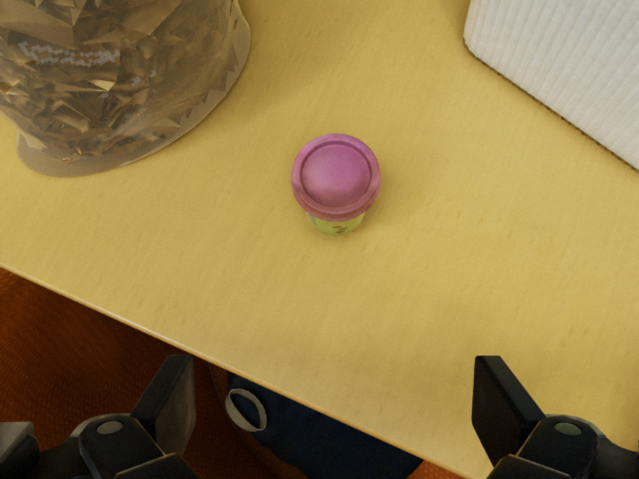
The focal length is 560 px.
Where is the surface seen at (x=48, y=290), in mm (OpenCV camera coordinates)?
(-221, 42, 458)

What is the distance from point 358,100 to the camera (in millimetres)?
375

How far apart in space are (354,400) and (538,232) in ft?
0.50

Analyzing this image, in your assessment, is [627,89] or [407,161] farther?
[407,161]

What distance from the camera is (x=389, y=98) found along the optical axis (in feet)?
1.23

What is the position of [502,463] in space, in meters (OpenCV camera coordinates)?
(0.031, 0.039, 0.097)

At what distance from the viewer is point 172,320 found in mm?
335

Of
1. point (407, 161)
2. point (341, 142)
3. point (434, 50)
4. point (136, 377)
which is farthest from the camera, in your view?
point (136, 377)

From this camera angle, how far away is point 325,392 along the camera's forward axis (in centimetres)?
32.1

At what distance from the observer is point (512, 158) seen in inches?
14.19

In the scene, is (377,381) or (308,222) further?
(308,222)

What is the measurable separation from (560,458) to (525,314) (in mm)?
240

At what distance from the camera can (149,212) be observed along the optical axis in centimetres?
35.6

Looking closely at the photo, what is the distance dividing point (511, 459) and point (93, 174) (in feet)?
1.09

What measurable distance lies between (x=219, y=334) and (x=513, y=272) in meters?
0.18

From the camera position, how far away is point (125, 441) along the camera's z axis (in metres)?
0.11

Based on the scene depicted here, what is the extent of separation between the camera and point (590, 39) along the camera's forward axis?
29.7cm

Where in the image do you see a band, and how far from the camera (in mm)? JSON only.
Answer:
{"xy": [236, 416], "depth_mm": 566}
